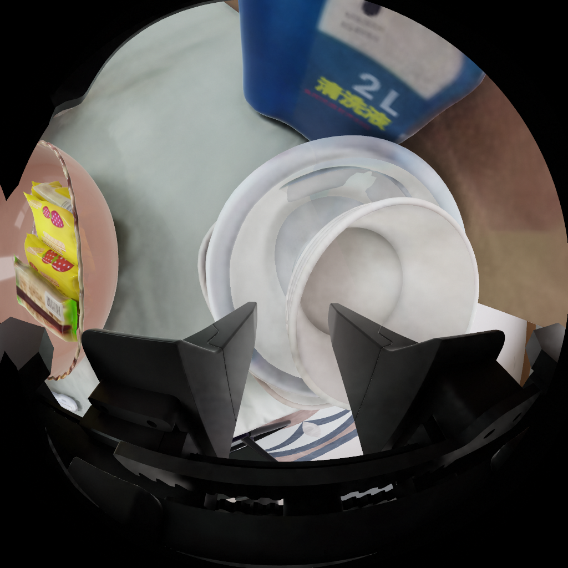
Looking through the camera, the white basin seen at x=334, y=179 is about 15.2 centimetres away.
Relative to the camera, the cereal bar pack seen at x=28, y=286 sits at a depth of 12.3 centimetres.
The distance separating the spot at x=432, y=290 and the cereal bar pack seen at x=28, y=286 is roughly 36.9 centimetres.
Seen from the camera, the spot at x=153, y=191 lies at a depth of 17.4 centimetres.
